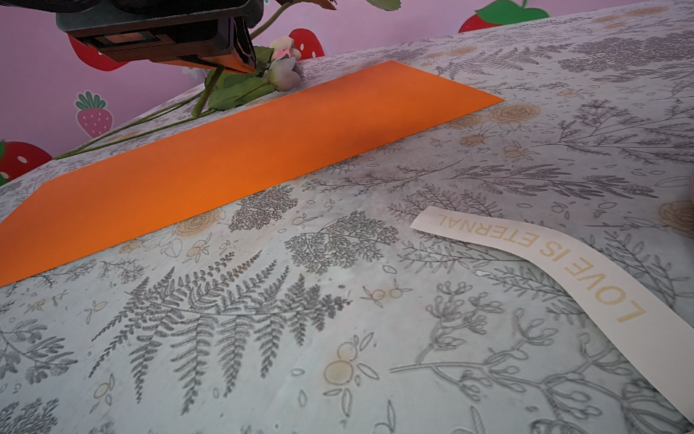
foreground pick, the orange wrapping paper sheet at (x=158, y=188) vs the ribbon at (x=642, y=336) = The ribbon.
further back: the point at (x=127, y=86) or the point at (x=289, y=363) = The point at (x=127, y=86).
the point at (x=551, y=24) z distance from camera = 46.8 cm.
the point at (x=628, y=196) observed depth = 17.9 cm.
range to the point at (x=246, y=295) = 19.4 cm.
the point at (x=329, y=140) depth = 33.7 cm.
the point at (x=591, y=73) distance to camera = 31.2 cm.
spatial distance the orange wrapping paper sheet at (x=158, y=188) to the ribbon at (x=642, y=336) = 39.5 cm.
